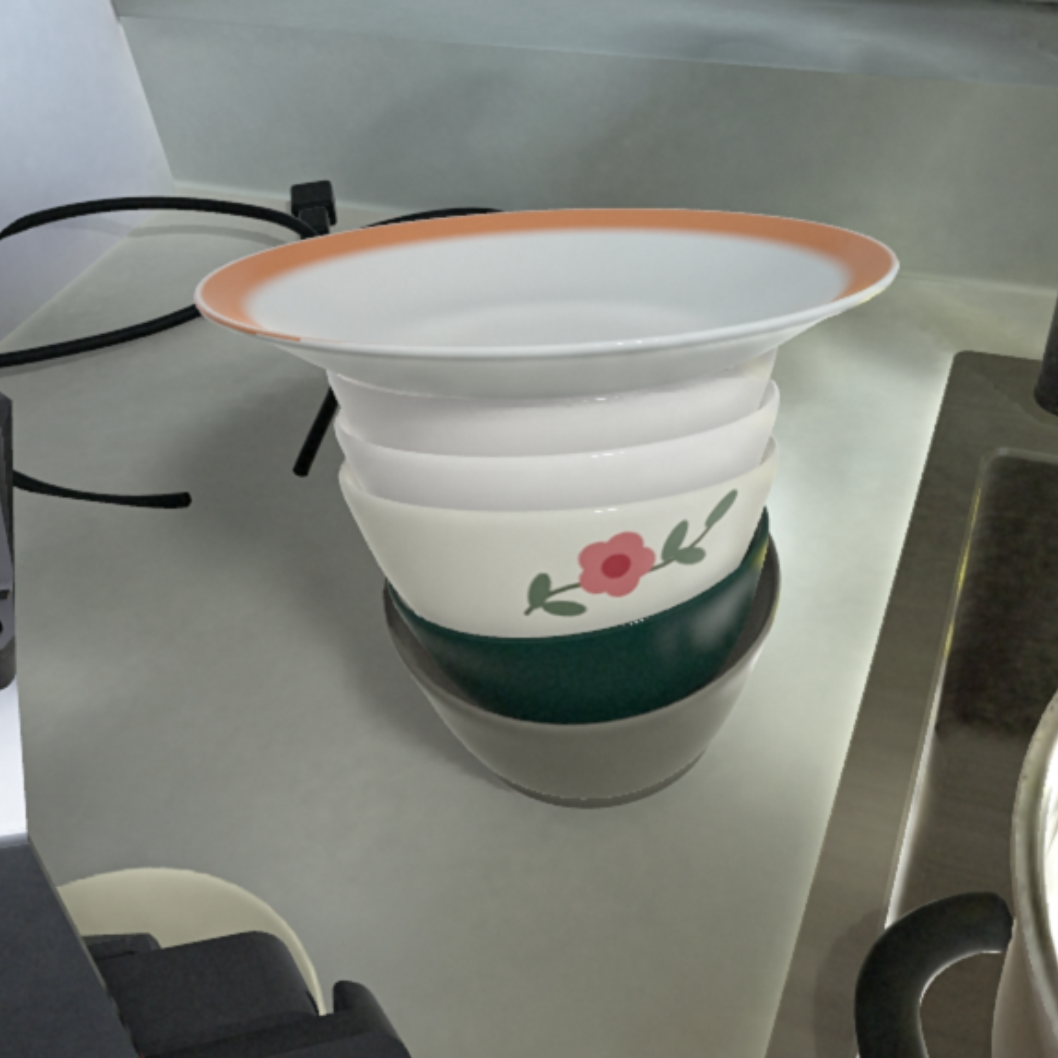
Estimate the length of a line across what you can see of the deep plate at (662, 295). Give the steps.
Physical span ≈ 16.7 cm
Opposite edges: (208, 320), (884, 288)
Span in pixels = sqrt((884 - 208)^2 + (320 - 288)^2) = 677 px
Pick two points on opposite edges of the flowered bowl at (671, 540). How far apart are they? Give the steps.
Physical span ≈ 10.7 cm
Opposite edges: (372, 552), (755, 529)
Span in pixels = sqrt((755 - 372)^2 + (552 - 529)^2) = 384 px
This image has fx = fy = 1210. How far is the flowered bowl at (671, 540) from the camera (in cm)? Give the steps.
Depth = focal length * physical span / span in pixels = 1210 * 10.7 / 384 = 33.7 cm
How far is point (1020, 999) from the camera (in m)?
0.372
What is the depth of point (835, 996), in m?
0.346
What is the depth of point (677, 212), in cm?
43.0
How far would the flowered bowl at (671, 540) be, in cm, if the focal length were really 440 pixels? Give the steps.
Depth = focal length * physical span / span in pixels = 440 * 10.7 / 384 = 12.3 cm
